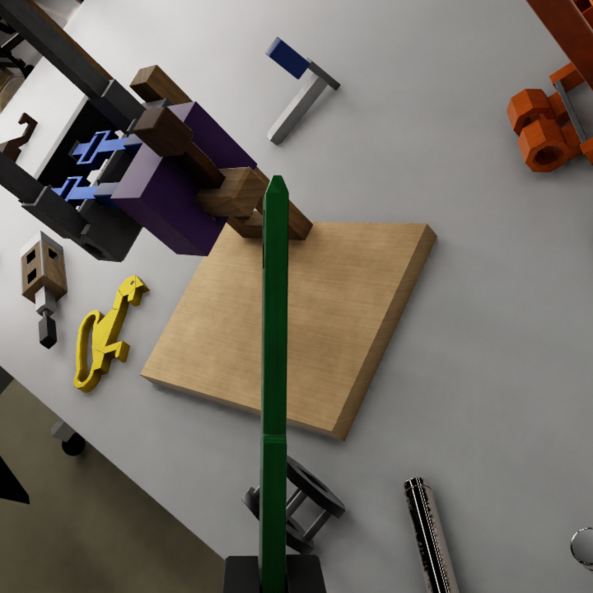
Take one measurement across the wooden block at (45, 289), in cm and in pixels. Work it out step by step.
True size ≈ 3.9 cm
Edges: (21, 291), (67, 288)
Size in pixels = √((67 - 21)² + (291 - 288)²) = 46 px
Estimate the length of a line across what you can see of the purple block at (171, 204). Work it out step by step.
True size ≈ 5.1 cm
Edges: (127, 168), (215, 241)
Size in pixels = √((215 - 127)² + (241 - 168)²) = 114 px
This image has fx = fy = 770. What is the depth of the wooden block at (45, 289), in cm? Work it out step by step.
Distance from the camera = focal length · true size / size in pixels = 770 · 3.9 / 46 = 65.3 cm
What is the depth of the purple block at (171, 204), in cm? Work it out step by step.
Distance from the camera = focal length · true size / size in pixels = 770 · 5.1 / 114 = 34.4 cm
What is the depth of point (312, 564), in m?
0.168
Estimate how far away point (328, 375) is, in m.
0.400
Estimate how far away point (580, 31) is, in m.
0.350
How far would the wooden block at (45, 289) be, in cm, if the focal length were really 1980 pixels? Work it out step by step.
Distance from the camera = focal length · true size / size in pixels = 1980 · 3.9 / 46 = 167.9 cm
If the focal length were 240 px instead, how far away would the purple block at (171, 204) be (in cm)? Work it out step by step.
Distance from the camera = focal length · true size / size in pixels = 240 · 5.1 / 114 = 10.7 cm
